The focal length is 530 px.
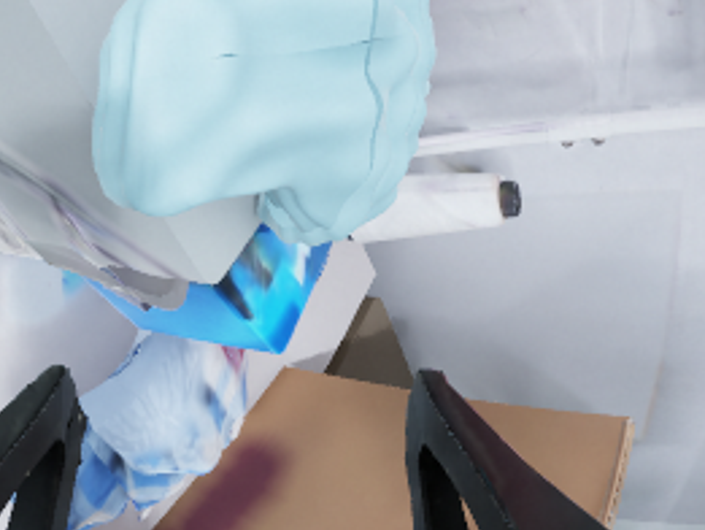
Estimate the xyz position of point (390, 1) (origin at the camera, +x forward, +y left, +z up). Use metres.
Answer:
(0.156, -0.015, 0.084)

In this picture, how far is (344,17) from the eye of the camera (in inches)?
5.49

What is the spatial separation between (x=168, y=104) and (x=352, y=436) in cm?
41.5

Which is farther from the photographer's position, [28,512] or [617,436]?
[617,436]

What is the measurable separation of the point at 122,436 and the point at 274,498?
17.2cm

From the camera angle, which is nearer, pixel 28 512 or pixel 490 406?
pixel 28 512

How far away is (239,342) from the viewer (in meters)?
0.282

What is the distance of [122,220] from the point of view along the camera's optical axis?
0.188m

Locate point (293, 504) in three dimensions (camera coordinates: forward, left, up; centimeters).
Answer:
(43.1, 4.3, -21.0)

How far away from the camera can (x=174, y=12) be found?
0.107 m

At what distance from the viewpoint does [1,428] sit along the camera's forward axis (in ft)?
0.217

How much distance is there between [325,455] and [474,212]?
0.858 feet

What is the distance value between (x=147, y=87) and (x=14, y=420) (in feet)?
0.263

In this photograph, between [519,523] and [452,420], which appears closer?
[519,523]

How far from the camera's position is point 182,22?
0.109m

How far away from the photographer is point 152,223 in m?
0.180

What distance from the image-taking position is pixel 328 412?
510 millimetres

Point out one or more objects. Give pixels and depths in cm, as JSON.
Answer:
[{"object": "pale blue cloth", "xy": [341, 50], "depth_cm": 14.5}]
